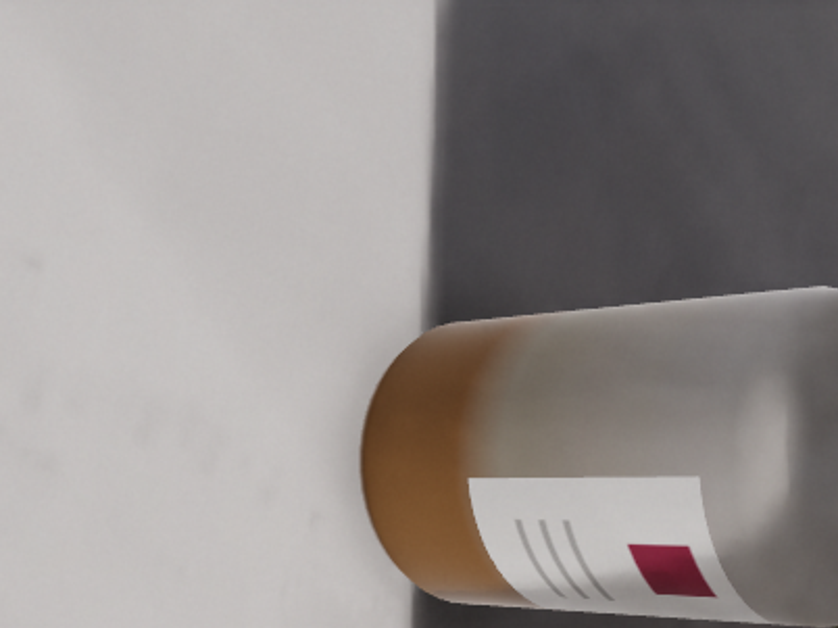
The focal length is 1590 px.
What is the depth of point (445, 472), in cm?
28.2
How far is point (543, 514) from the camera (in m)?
0.268
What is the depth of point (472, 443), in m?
0.278
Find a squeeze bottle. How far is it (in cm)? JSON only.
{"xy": [597, 416], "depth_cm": 26.0}
